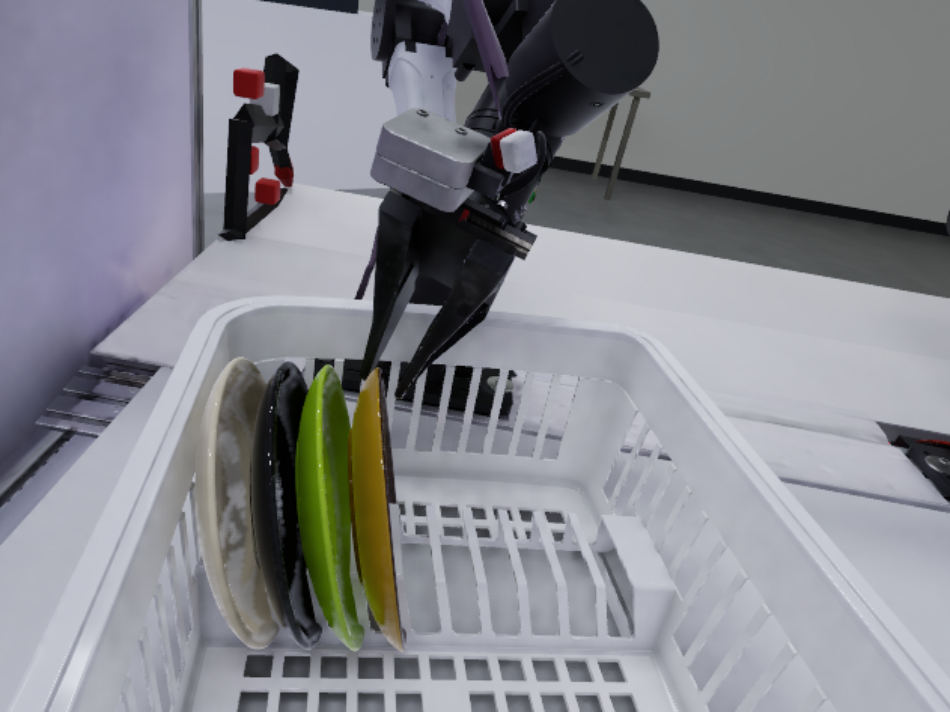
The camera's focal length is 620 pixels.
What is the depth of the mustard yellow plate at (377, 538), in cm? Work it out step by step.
Real span ≈ 12.3 cm
Edges: (364, 381), (382, 630)
Span in pixels = √((382 − 364)² + (630 − 381)²) = 250 px
Distance = focal length × real span ÷ span in pixels = 620 × 12.3 ÷ 250 = 30.5 cm
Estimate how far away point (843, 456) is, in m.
0.621
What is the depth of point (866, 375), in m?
0.780
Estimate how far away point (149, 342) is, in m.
0.609
